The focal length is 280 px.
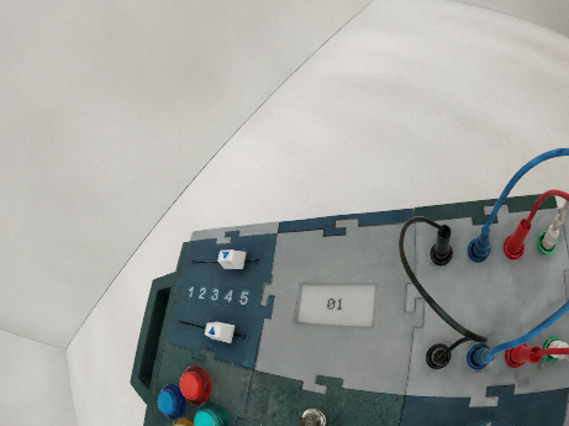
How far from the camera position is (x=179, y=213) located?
44.5 cm

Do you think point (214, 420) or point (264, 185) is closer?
point (214, 420)

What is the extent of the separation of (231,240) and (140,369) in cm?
16.3

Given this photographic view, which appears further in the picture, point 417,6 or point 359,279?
point 417,6

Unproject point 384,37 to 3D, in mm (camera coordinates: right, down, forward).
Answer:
(178, -294, 384)

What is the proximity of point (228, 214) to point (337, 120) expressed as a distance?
19.7cm

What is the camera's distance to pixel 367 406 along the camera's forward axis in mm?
121

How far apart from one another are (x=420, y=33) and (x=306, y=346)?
1.530ft

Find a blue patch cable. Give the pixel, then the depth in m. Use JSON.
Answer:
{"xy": [538, 158], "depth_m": 0.068}

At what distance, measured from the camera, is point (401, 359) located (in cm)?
12.6

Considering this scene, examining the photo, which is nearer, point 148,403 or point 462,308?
point 462,308

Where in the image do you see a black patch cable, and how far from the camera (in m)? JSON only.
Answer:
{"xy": [468, 332], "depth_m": 0.060}

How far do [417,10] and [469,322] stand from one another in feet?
1.710

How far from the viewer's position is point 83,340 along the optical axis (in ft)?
1.479

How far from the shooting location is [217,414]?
15.3 cm

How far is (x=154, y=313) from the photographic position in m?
0.243

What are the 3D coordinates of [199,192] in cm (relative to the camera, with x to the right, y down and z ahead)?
(-14.0, -3.6, 44.1)

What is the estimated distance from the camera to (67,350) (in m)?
0.477

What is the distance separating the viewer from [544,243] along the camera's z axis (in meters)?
0.104
